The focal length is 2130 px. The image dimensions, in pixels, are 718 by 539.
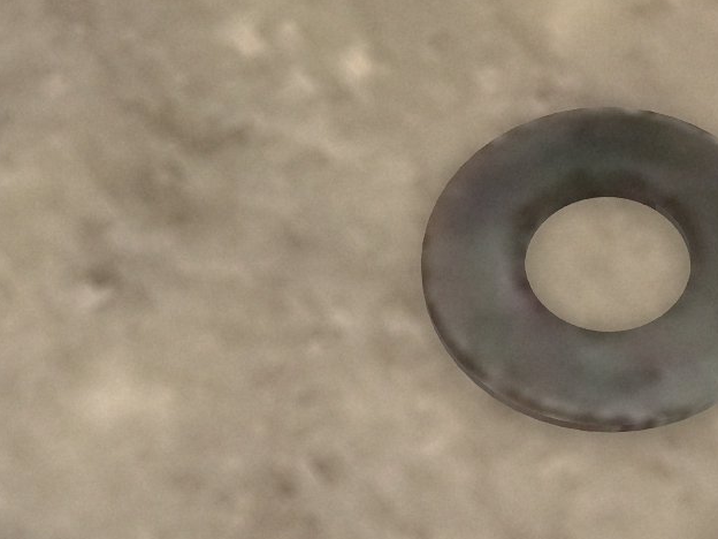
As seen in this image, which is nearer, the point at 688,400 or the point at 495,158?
the point at 688,400

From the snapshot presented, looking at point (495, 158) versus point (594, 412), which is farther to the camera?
point (495, 158)

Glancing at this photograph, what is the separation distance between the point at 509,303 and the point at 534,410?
0.018 m

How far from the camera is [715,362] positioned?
0.309 metres

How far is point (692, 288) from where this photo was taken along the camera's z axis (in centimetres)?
31.6

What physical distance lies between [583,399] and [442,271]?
3.0 centimetres

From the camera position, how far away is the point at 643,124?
13.05 inches

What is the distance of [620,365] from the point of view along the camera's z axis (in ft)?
1.016

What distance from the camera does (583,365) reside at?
0.310m

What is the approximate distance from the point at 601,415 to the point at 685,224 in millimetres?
35

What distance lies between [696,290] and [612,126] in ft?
0.106

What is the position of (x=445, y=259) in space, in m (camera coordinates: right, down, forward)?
(0.013, -0.001, 0.322)

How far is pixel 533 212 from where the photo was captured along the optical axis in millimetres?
325

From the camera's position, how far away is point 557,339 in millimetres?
313

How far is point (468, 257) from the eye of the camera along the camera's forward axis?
322mm

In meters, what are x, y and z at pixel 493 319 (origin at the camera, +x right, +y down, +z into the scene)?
(0.020, 0.007, 0.316)
